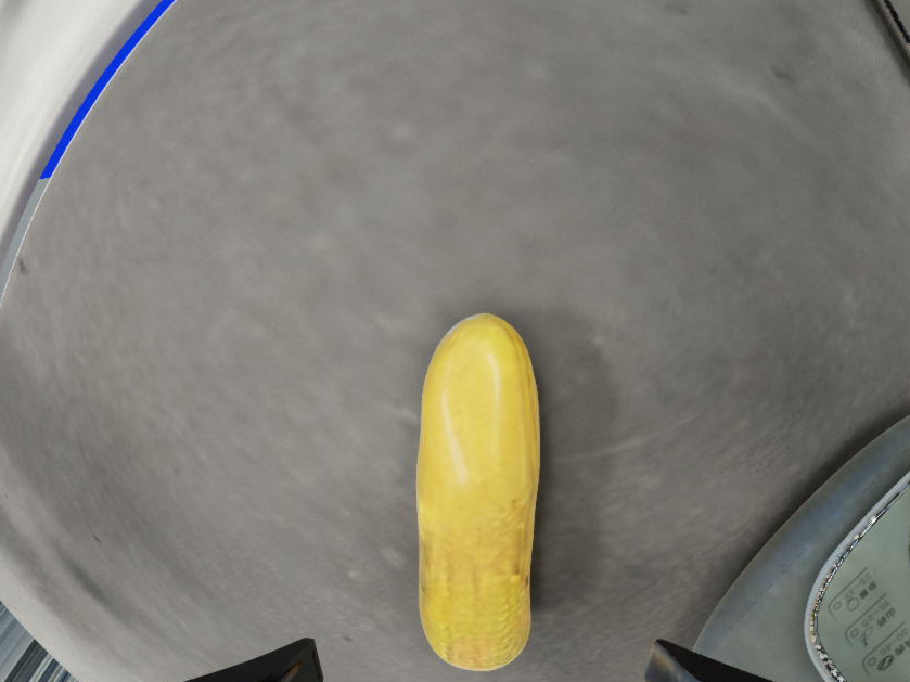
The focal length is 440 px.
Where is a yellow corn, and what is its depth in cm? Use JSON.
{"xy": [459, 581], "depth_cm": 11.6}
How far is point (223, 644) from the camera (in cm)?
19.3
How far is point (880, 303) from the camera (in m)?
0.126
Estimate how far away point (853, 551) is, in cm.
9.5
